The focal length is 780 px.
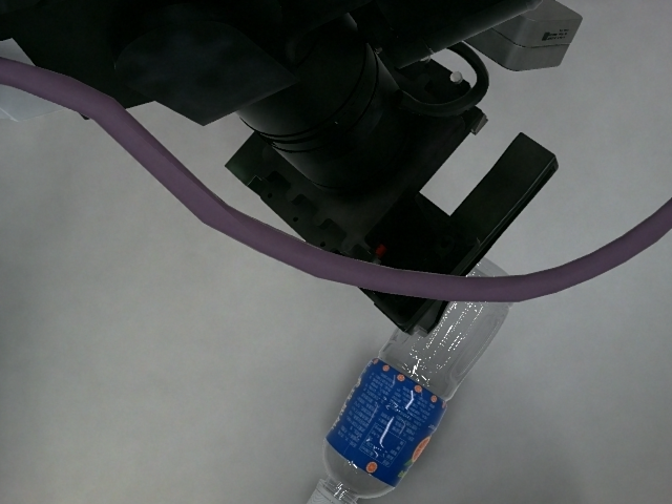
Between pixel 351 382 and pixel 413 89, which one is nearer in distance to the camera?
pixel 413 89

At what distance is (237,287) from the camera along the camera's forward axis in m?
0.61

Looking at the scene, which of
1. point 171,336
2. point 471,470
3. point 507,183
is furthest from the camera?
point 171,336

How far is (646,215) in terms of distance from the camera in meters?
0.59

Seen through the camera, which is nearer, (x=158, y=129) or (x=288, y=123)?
(x=288, y=123)

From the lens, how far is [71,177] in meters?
0.64

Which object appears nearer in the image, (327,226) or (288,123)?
(288,123)

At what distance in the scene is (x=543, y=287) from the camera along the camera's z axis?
0.714 feet

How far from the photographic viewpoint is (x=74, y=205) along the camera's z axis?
638mm

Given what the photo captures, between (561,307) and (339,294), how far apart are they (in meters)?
0.17

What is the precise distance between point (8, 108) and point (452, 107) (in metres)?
0.18

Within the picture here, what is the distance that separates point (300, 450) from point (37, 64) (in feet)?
1.41

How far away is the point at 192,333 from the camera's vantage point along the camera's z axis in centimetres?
60.4

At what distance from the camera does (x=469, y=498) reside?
557 millimetres

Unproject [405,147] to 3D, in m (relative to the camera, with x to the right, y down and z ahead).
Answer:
(0.030, -0.045, 0.331)

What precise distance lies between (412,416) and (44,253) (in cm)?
32.9

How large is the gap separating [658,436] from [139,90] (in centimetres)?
47.8

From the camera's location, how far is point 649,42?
0.62m

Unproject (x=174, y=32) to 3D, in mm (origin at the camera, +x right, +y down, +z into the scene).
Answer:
(-39, -54, 189)

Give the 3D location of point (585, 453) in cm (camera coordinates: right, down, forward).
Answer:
(17.9, 14.4, 55.6)

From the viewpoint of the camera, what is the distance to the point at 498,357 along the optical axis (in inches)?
22.71

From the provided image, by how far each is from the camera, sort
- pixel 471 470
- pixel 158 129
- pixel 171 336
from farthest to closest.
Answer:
pixel 158 129, pixel 171 336, pixel 471 470

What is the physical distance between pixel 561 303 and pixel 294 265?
1.389ft
